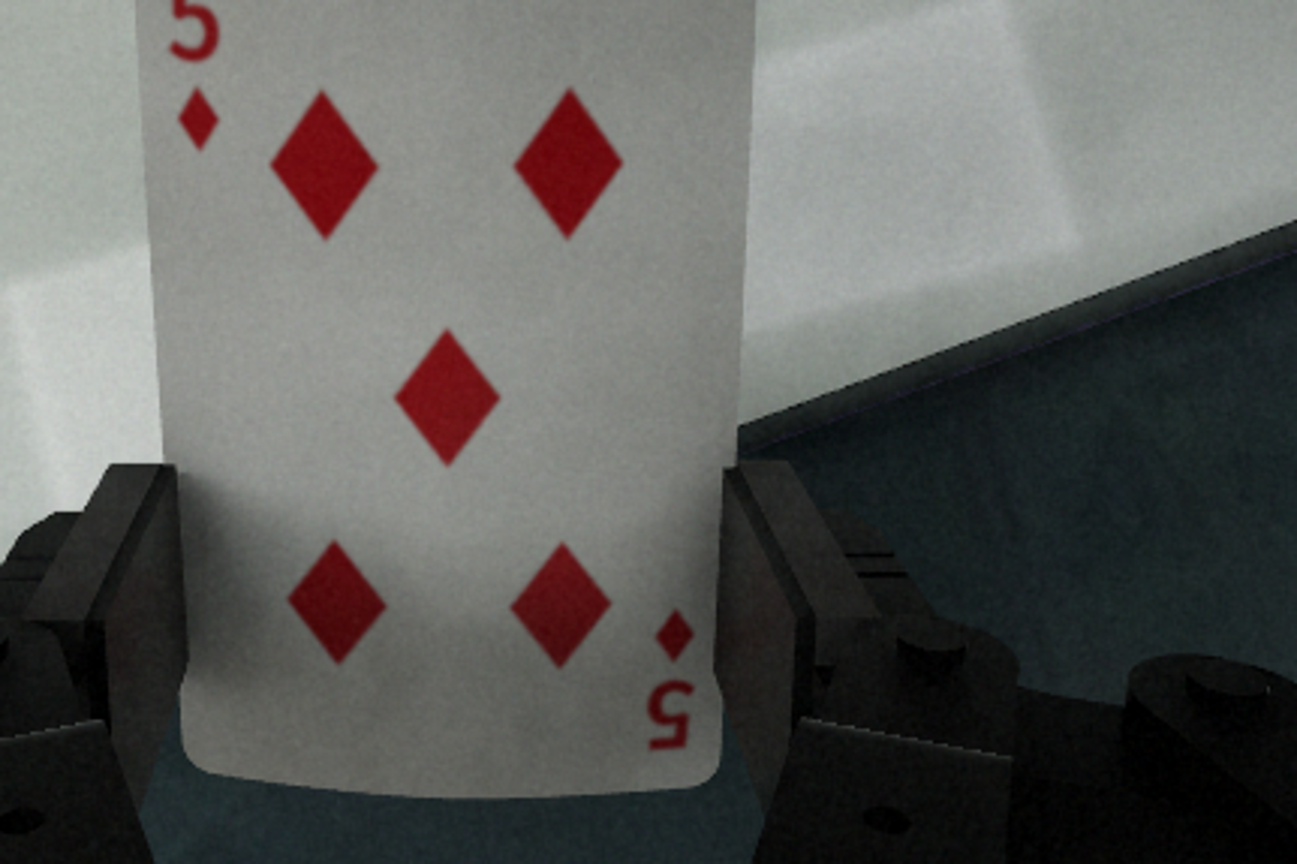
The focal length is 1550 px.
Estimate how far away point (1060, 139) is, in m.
0.241
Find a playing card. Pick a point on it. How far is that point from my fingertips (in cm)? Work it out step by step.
Where the fingertips would meet: pixel (448, 565), depth ~ 15.4 cm
Playing card: pixel (428, 103), depth ~ 13.7 cm
Forward = object depth - fingertip depth = 13.7 - 15.4 = -1.7 cm
Right of the fingertips ~ -0.2 cm
Down from the fingertips ~ -4.4 cm
Distance = sqrt(forward**2 + right**2 + down**2) = sqrt((-1.7)**2 + (-0.2)**2 + (-4.4)**2) = 4.7 cm
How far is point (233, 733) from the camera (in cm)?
16.0
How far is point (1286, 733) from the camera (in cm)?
10.0
